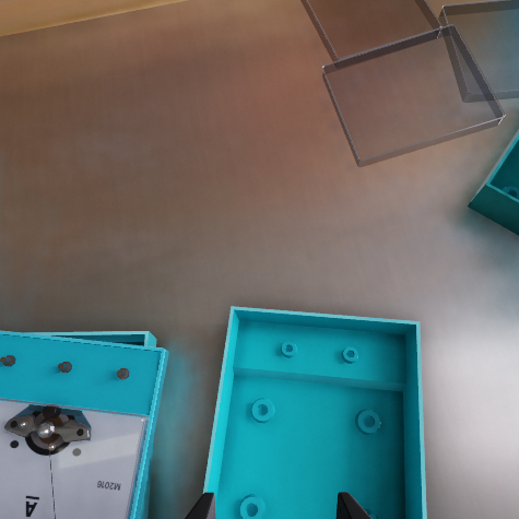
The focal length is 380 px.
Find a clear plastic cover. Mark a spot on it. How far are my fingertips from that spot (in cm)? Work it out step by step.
Where the fingertips would meet: at (276, 509), depth ≈ 11.0 cm
Clear plastic cover: at (393, 115), depth ≈ 24.4 cm
Ahead = object depth - fingertip depth = 24.4 - 11.0 = 13.4 cm
Right of the fingertips ≈ 8.0 cm
Down from the fingertips ≈ -18.0 cm
Distance = √(ahead² + right² + down²) = √(13.4² + 8.0² + (-18.0)²) = 23.8 cm
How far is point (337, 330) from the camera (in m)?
0.205
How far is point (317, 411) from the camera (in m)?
0.198
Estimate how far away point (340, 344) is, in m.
0.202
